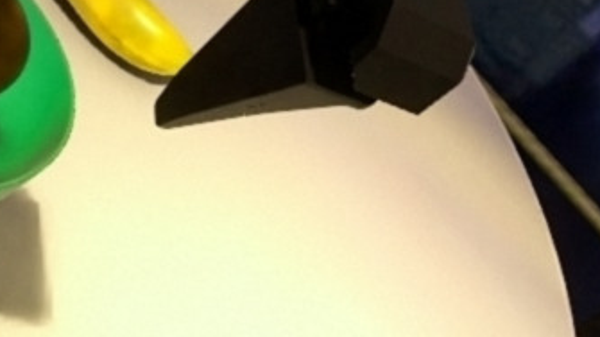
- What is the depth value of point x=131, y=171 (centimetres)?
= 54
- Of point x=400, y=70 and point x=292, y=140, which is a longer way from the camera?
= point x=292, y=140
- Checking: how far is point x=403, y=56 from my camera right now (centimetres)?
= 29
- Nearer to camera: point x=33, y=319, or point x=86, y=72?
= point x=33, y=319
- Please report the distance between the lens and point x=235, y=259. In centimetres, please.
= 55
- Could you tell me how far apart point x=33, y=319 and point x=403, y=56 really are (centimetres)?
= 22
